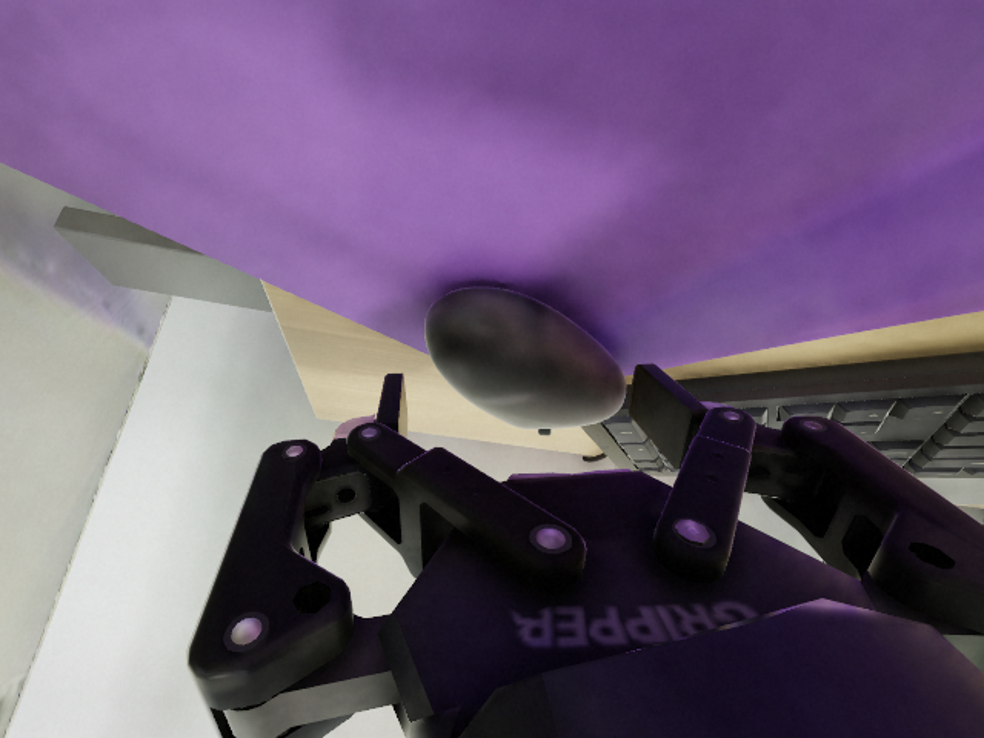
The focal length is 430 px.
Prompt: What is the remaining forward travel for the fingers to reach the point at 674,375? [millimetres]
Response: 31

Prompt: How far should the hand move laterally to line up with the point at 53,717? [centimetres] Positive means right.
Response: -29.2

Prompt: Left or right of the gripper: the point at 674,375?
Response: right

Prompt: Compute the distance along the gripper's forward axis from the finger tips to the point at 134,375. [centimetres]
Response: 10.8

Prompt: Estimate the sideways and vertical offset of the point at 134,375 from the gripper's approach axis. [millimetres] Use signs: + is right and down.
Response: [-225, 46]

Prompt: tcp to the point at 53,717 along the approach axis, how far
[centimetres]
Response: 2.4

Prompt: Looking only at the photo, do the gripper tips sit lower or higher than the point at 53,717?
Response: higher

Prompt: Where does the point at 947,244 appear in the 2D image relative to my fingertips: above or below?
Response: above

